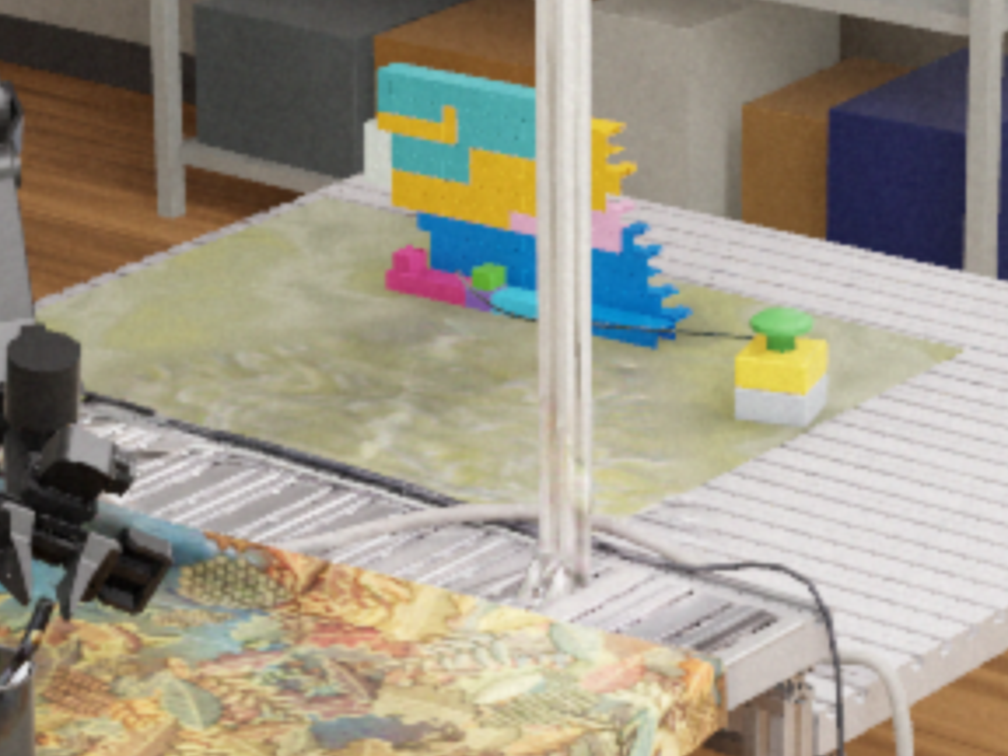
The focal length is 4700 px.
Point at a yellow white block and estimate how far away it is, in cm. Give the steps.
Pixel: (785, 369)
Endpoints: (780, 308), (780, 423)
Size in pixels = 423 − 308 = 115 px
Real size ≈ 10.6 cm
Distance from the camera = focal length × real size / size in pixels = 4700 × 10.6 / 115 = 433.2 cm
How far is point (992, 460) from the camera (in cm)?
420.5
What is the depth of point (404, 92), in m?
4.672
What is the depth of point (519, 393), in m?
4.424
